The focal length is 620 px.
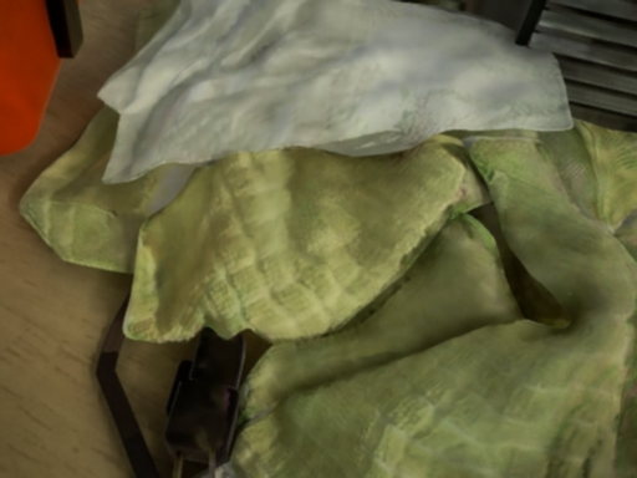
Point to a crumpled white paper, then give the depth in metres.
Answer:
[340, 70], 0.211 metres

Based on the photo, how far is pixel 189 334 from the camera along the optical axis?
0.659 feet

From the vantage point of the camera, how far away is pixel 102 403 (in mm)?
211

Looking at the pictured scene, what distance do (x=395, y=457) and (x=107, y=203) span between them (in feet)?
0.483

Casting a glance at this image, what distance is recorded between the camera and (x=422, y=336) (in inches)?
7.14

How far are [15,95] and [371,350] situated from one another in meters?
0.161

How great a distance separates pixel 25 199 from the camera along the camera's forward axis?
9.55 inches

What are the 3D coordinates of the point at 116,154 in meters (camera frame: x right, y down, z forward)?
(-0.073, -0.030, 0.224)

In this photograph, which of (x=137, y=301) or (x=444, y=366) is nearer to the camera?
(x=444, y=366)

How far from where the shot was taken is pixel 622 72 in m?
0.225

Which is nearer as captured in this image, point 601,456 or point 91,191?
point 601,456

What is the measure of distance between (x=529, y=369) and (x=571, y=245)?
0.040 metres

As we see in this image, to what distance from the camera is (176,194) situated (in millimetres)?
244

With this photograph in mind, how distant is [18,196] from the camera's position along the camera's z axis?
0.263 meters

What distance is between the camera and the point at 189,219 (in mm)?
204

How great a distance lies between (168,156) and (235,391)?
7.9 centimetres

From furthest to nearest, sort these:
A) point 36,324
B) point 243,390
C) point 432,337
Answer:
point 36,324 > point 243,390 > point 432,337

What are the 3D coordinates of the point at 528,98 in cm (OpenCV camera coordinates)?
(6.4, -4.3, 19.0)
